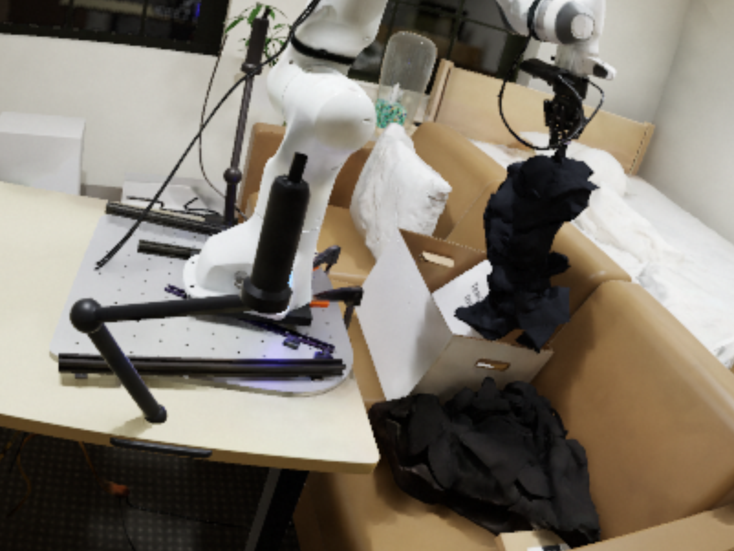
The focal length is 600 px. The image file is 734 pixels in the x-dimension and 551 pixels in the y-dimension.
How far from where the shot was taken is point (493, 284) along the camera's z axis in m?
1.359

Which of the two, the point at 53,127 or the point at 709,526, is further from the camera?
the point at 53,127

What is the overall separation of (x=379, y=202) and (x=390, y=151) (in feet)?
0.636

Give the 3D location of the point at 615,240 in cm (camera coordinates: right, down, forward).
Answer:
(95.1, -12.5, 217.2)

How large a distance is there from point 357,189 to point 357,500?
48.23 inches

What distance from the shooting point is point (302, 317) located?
0.971 m

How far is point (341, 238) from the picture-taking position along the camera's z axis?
2088mm

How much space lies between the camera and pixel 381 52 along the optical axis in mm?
2943

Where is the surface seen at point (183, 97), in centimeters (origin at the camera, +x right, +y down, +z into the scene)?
(-84.3, -83.2, 264.0)

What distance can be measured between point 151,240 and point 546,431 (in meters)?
0.890

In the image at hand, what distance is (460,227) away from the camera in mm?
1871

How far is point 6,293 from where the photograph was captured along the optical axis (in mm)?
828

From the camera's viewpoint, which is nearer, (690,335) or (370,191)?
(690,335)

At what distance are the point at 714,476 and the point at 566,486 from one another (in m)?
0.299

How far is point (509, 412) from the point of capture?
1255 mm

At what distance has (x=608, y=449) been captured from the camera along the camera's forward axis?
3.824 feet

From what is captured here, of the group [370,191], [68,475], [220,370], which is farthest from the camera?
[370,191]

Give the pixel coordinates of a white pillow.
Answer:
(381, 209)

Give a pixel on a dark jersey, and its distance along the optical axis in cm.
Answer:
(548, 204), 123.4 cm

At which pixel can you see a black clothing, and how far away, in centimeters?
(432, 454), 114.9 centimeters
